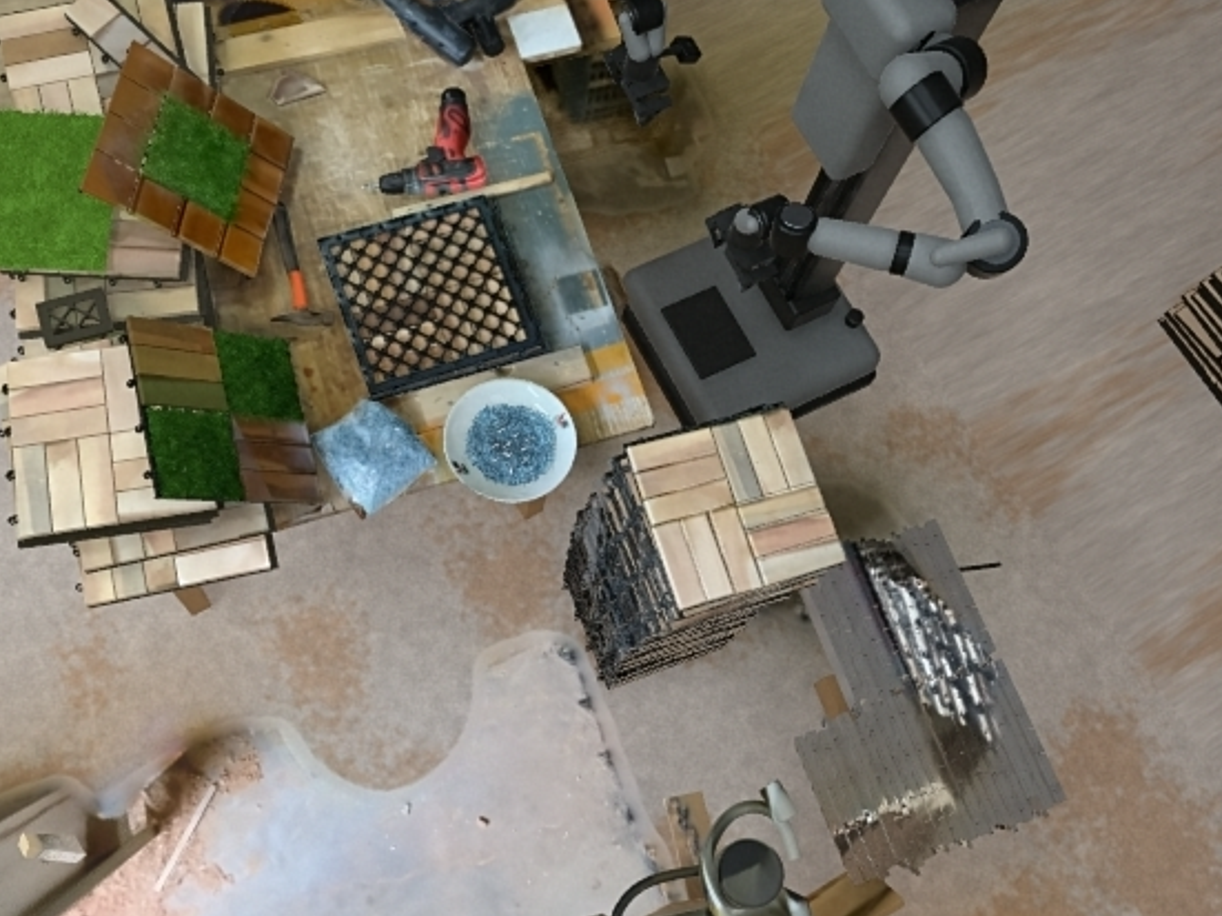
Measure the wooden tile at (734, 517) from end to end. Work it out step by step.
Actual span ≈ 30.9 cm
Edge pixels: (706, 421), (756, 589)
Span in the image = √((756 − 706)² + (589 − 421)²) = 175 px
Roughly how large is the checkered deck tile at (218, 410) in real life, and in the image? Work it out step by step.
Actual span ≈ 29.9 cm
Edge pixels: (203, 326), (235, 501)
Span in the image = √((235 − 203)² + (501 − 326)²) = 178 px
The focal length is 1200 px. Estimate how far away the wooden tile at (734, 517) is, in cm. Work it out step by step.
Distance from the camera = focal length × actual span / span in the image = 1200 × 30.9 / 175 = 211.9 cm
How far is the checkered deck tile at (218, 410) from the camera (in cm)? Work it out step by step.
Distance from the camera = focal length × actual span / span in the image = 1200 × 29.9 / 178 = 201.6 cm
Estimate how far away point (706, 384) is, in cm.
275.7
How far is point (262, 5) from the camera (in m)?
2.291
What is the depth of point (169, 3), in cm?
218.4
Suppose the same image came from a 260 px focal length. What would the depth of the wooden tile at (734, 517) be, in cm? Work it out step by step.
Distance from the camera = focal length × actual span / span in the image = 260 × 30.9 / 175 = 45.9 cm
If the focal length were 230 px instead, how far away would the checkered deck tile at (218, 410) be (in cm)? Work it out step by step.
Distance from the camera = focal length × actual span / span in the image = 230 × 29.9 / 178 = 38.6 cm
